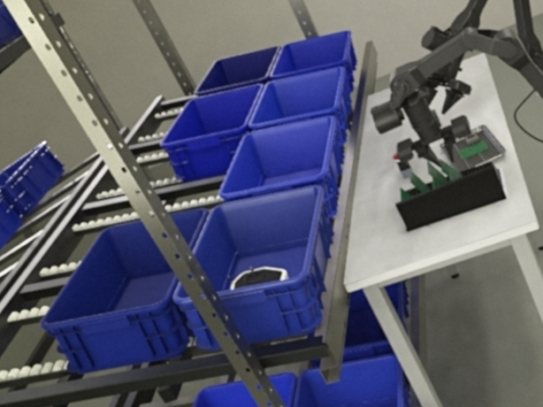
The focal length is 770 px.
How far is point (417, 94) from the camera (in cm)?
177.2
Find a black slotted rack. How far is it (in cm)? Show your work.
Position in the image: (472, 183)
Edge pixels: (398, 213), (503, 178)
Size in pixels = √((503 − 398)² + (213 − 178)²) = 111 px
Actual size ≈ 29.2 cm
Distance = focal length × actual size / size in pixels = 770 × 29.2 / 111 = 202.6 cm
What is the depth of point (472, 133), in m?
2.24
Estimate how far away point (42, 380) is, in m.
1.79
